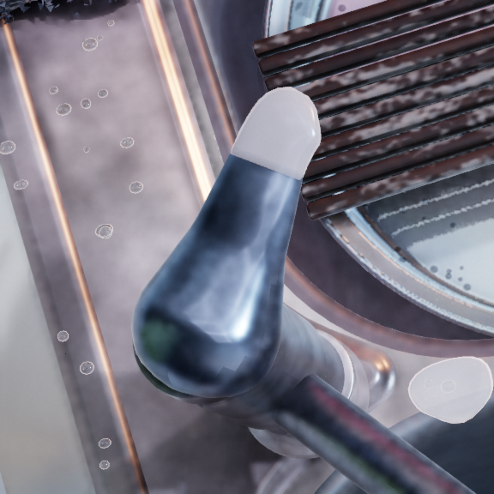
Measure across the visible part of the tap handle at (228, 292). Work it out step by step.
True size ≈ 10.4 cm
Endpoints: (167, 394), (320, 139)
Apparent size = sqrt((320 - 167)^2 + (394 - 139)^2) = 297 px
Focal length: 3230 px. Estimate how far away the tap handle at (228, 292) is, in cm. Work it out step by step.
Depth = focal length * true size / apparent size = 3230 * 10.4 / 297 = 113.1 cm
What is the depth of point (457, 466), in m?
1.274
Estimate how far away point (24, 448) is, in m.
1.222
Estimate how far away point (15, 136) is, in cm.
125.9
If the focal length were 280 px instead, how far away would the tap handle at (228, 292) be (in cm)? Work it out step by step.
Depth = focal length * true size / apparent size = 280 * 10.4 / 297 = 9.8 cm
